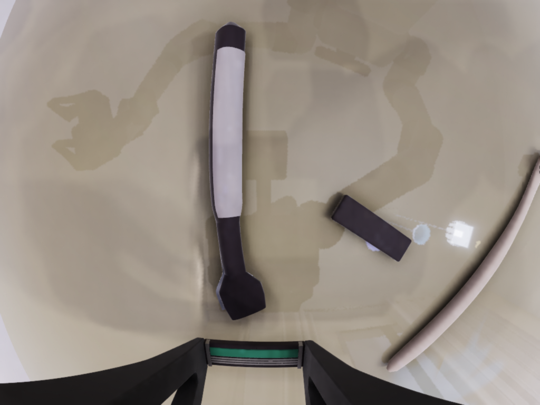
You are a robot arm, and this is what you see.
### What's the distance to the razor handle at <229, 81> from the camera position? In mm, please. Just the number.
82

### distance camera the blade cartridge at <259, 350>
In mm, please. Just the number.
80

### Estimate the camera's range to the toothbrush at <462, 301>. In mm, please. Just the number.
96

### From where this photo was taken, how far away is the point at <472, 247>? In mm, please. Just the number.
103

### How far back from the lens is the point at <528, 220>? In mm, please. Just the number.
101

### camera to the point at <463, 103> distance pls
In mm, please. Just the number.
96

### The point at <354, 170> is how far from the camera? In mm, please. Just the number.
99

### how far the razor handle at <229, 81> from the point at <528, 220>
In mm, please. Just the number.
196

